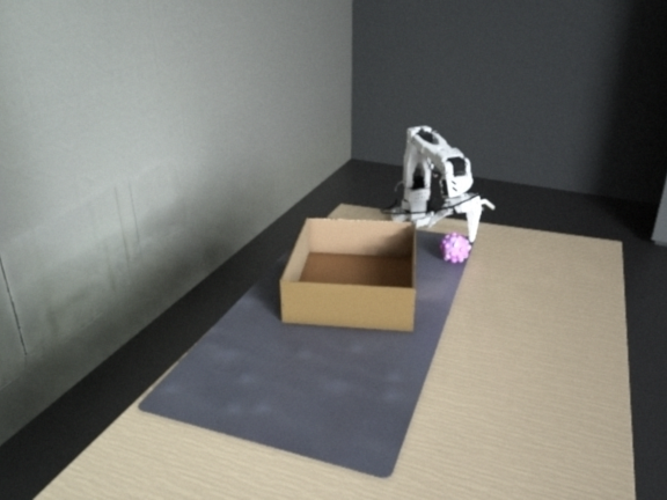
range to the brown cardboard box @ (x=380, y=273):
4 feet
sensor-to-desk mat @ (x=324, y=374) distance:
3 feet
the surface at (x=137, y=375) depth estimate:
7 feet
